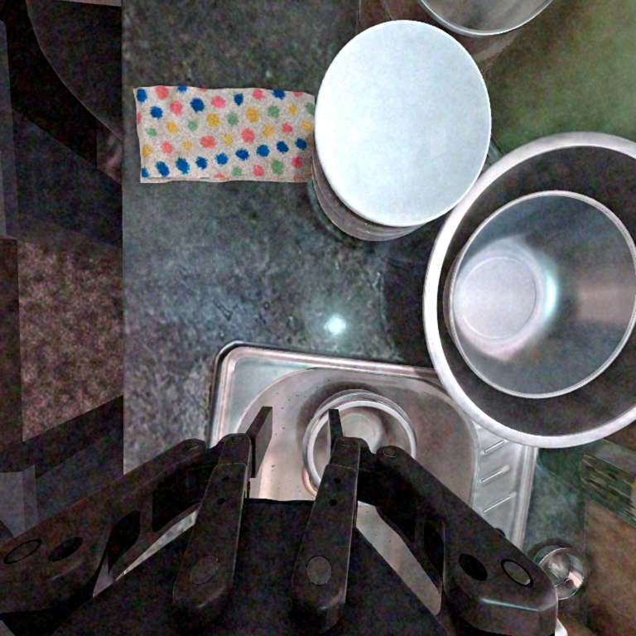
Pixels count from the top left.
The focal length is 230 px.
<question>What's the remaining forward stroke to the metal bowl located at (545, 317) (inches)?</question>
<answer>6 inches</answer>
<question>What's the remaining forward stroke to the polka dot cloth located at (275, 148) (inches)?</question>
<answer>5 inches</answer>
<question>What's the remaining forward stroke to point (523, 250) (inches)?</question>
<answer>5 inches</answer>
<question>What's the remaining forward stroke to point (277, 321) (inches)?</question>
<answer>5 inches</answer>
<question>What's the remaining forward stroke to point (172, 36) (inches)?</question>
<answer>5 inches</answer>
<question>Test item: indicate whether the metal bowl located at (545, 317) is located left or right of the gripper.</question>
<answer>right</answer>
